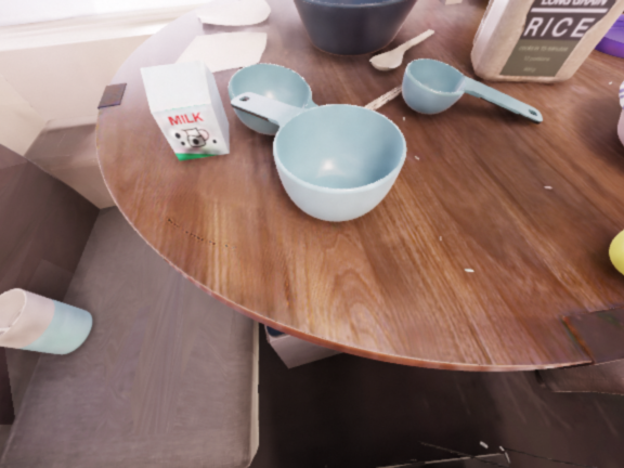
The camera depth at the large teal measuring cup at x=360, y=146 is 231 millimetres.
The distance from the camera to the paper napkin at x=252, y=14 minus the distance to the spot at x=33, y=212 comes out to -410 millimetres.
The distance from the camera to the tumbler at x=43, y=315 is 687 millimetres.
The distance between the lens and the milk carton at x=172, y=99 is 215 millimetres.
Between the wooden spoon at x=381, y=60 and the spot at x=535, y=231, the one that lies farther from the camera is the wooden spoon at x=381, y=60.
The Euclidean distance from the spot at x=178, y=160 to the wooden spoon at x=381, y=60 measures 286 millimetres.
